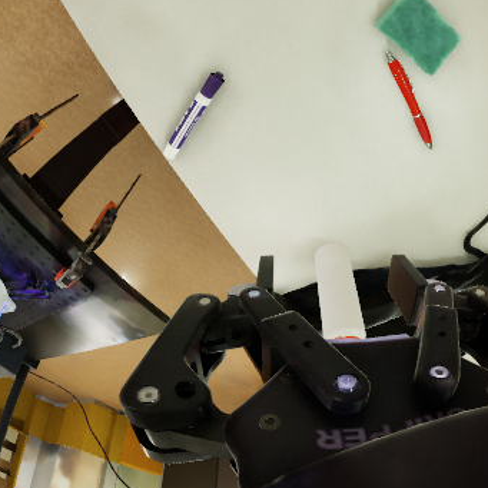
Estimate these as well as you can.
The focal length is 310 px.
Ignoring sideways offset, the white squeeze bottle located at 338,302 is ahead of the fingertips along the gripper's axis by 0.169 metres.
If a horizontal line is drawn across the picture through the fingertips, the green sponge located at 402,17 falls above it.
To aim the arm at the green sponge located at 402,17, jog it 0.096 metres to the right and 0.195 metres up.
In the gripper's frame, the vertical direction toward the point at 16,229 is down.
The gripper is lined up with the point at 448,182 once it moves 0.211 metres to the right and 0.010 metres up.
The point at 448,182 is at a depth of 0.389 metres.
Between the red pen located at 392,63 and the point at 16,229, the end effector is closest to the red pen.
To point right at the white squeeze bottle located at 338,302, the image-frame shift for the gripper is down.
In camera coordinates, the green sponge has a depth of 0.248 metres.
